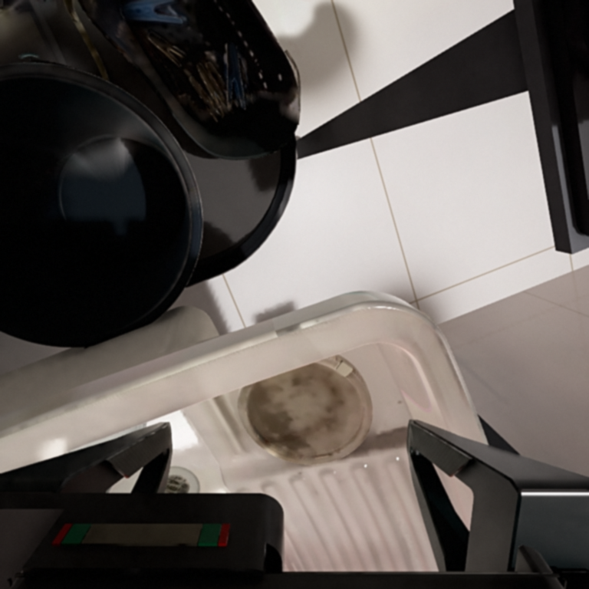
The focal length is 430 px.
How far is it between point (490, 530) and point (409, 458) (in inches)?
2.32

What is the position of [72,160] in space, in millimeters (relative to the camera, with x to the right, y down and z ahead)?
(-316, -191, 608)

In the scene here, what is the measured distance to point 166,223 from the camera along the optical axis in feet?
2.13

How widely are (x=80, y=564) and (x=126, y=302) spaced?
0.46 meters

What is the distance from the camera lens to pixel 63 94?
16.24 inches

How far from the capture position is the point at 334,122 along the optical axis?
62.7 centimetres

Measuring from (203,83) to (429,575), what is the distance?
0.65 meters

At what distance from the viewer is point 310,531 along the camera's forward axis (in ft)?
1.13

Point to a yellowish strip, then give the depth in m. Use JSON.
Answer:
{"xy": [75, 20], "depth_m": 0.511}

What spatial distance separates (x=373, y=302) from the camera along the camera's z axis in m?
0.24

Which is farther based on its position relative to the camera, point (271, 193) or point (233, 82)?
point (271, 193)

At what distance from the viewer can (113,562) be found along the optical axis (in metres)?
0.08

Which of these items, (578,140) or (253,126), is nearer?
(578,140)

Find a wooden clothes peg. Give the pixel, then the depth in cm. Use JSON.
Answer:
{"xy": [159, 44], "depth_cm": 57.3}

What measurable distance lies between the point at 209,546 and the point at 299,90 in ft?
1.85

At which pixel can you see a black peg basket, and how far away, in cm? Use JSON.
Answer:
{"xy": [173, 86], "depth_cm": 59.6}

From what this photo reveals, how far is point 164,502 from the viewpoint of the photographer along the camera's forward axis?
92 millimetres

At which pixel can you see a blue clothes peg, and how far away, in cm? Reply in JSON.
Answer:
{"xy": [142, 10], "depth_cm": 56.0}

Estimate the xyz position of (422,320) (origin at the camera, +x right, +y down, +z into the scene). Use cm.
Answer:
(7.2, 1.5, 24.2)

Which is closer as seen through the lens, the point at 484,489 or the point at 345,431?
the point at 484,489

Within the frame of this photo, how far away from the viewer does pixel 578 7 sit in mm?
175
